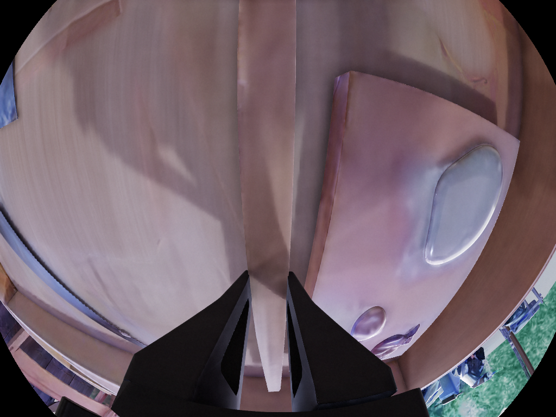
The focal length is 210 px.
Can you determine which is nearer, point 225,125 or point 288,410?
point 225,125

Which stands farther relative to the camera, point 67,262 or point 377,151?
point 67,262

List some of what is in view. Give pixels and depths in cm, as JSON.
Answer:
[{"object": "blue bladed hand saw", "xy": [62, 291], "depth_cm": 16.8}, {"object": "thin wooden stick", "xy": [273, 64], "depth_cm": 5.8}, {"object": "pinkish wooden board", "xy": [378, 231], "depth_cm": 10.0}]

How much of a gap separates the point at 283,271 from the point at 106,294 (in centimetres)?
21.7

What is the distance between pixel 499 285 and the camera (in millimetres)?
111

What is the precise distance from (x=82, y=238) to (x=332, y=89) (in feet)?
0.738

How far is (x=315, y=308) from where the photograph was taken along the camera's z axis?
66 millimetres

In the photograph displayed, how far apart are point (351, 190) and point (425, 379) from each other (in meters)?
0.321

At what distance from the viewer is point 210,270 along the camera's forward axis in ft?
0.463

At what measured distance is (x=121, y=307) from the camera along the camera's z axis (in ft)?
0.569

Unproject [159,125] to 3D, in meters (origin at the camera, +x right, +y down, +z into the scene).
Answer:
(-0.064, -0.045, 0.095)

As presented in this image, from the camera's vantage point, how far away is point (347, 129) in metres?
0.077

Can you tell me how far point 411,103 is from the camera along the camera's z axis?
0.232 ft

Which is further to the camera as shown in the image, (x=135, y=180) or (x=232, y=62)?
(x=135, y=180)

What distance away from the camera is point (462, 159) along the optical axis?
80 mm

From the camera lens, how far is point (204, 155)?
0.104m

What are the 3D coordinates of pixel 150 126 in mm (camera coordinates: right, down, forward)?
(-71, -45, 95)

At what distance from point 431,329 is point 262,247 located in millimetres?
287
